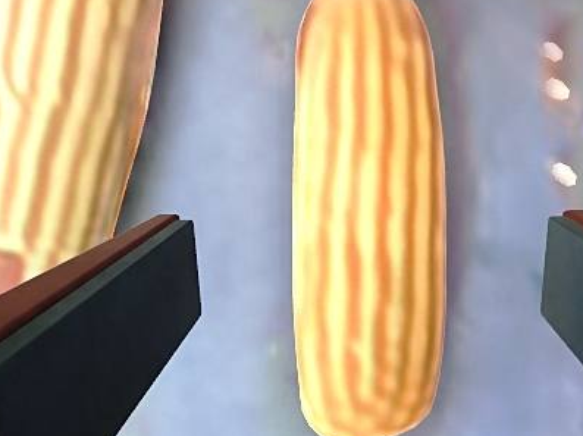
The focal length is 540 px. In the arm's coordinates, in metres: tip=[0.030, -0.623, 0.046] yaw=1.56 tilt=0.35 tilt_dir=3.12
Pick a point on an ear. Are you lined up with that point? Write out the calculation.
Ear: at (27, 151)
Going straight down, the gripper lands at: (365, 263)
Gap right in the image ≈ -0.094 m
Gap up in the image ≈ 0.031 m
Image right, in the arm's axes = (cos(yaw), sin(yaw)) = (cos(1.56), sin(1.56)) = (0.011, 1.000)
Image up, in the arm's axes = (-sin(yaw), cos(yaw)) = (-1.000, 0.011)
Move = gap right × image right + gap up × image up = -0.094 × (0.011, 1.000) + 0.031 × (-1.000, 0.011) = (-0.032, -0.094) m
Target = tip + move = (0.030, -0.623) + (-0.032, -0.094) = (-0.002, -0.717) m
Distance to move = √((-0.032)² + (-0.094)²) = 0.099 m
Lined up (within 0.02 m)? 0.099 ≥ 0.02, so no
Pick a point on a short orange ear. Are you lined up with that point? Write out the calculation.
Short orange ear: at (378, 94)
Going straight down, the gripper lands at: (365, 263)
Gap right in the image ≈ 0.003 m
Gap up in the image ≈ 0.047 m
Image right, in the arm's axes = (cos(yaw), sin(yaw)) = (cos(1.56), sin(1.56)) = (0.011, 1.000)
Image up, in the arm's axes = (-sin(yaw), cos(yaw)) = (-1.000, 0.011)
Move = gap right × image right + gap up × image up = 0.003 × (0.011, 1.000) + 0.047 × (-1.000, 0.011) = (-0.047, 0.004) m
Target = tip + move = (0.030, -0.623) + (-0.047, 0.004) = (-0.017, -0.619) m
Distance to move = √((-0.047)² + 0.004²) = 0.047 m
Lined up (within 0.02 m)? 0.047 ≥ 0.02, so no
